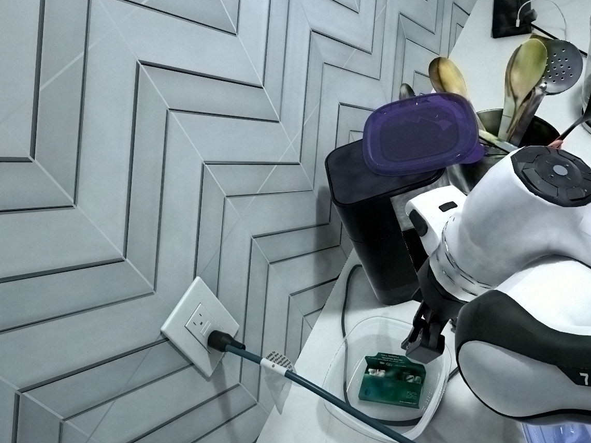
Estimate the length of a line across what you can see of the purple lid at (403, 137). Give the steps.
True size ≈ 17.0 cm
Edge pixels: (362, 145), (477, 123)
Size in the image = √((477 - 362)² + (145 - 123)²) = 117 px
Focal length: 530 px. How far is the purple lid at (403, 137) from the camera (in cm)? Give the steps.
Depth = focal length · true size / size in the image = 530 · 17.0 / 117 = 77.0 cm
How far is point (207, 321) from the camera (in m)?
0.68
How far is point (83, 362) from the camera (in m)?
0.54
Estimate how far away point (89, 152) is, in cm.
52.5
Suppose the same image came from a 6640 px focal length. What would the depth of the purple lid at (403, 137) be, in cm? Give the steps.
Depth = focal length · true size / size in the image = 6640 · 17.0 / 117 = 964.8 cm
